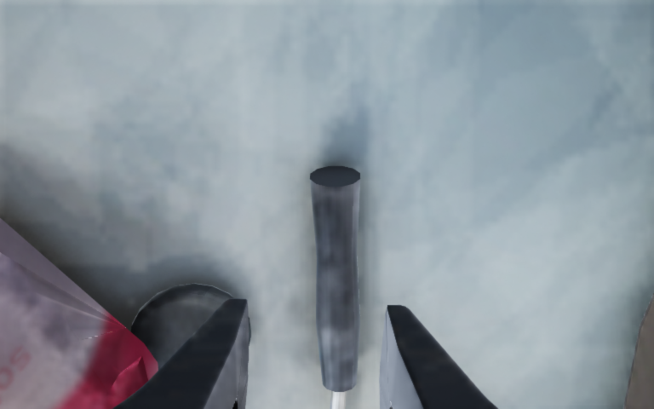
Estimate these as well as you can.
1. Estimate depth: the spot at pixel column 650, row 319. A rough figure will do.
0.13 m
2. The spot at pixel column 36, row 406 and the spot at pixel column 194, row 377: which of them is farther from the lens?
the spot at pixel column 36, row 406
3. Work out how far the black screwdriver located at column 334, row 224 is from the camera's viewpoint. A rough figure will do.
0.12 m
4. Report the depth value at the spot at pixel column 159, row 355. A rough figure will do.
0.14 m
